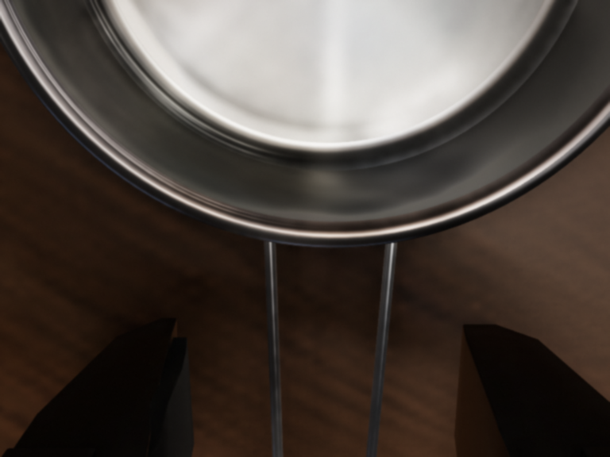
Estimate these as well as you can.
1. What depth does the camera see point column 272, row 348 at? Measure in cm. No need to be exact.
about 11cm
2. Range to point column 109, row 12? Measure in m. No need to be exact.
about 0.13m
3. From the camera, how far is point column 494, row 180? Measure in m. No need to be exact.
about 0.11m
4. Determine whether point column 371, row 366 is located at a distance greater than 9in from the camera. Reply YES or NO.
NO
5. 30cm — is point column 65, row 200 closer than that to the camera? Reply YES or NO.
YES
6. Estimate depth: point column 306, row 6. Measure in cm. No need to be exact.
about 13cm
